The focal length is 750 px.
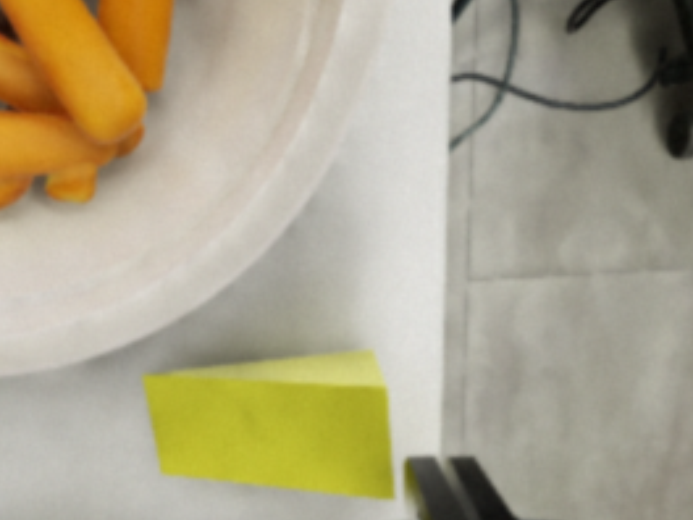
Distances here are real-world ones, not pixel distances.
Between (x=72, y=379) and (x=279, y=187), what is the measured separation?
9.6 cm

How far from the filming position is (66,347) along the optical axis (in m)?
0.131

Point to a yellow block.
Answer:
(300, 445)

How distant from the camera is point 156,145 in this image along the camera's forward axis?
17.2 cm

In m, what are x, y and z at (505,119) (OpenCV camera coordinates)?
(0.202, -0.178, 1.052)

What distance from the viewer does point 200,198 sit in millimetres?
142

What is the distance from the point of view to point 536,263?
1.100 metres

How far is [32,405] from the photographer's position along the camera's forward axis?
0.620ft

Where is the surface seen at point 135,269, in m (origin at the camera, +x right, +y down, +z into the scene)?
(-0.040, 0.002, 0.137)

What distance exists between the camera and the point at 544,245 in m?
1.096

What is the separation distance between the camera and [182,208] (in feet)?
0.475

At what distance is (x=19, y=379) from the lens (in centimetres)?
18.7
